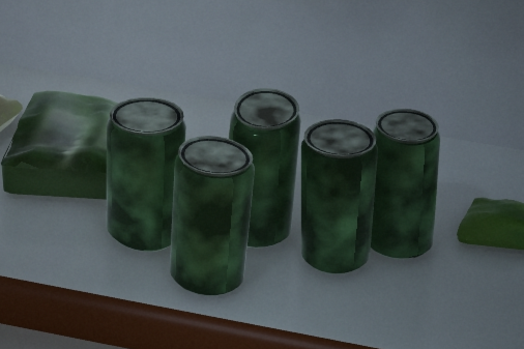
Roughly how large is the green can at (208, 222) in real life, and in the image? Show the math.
True span ≈ 12.4 cm
Edges: (202, 294), (217, 136)
Span in the image = √((217 − 202)² + (294 − 136)²) = 159 px
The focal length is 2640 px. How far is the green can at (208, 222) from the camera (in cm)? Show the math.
Distance from the camera = focal length × true span / span in the image = 2640 × 12.4 / 159 = 205.9 cm
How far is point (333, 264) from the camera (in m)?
2.094
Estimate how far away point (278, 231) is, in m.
2.130
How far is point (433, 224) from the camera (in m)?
2.127
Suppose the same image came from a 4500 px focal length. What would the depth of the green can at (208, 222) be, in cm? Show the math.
Distance from the camera = focal length × true span / span in the image = 4500 × 12.4 / 159 = 350.9 cm
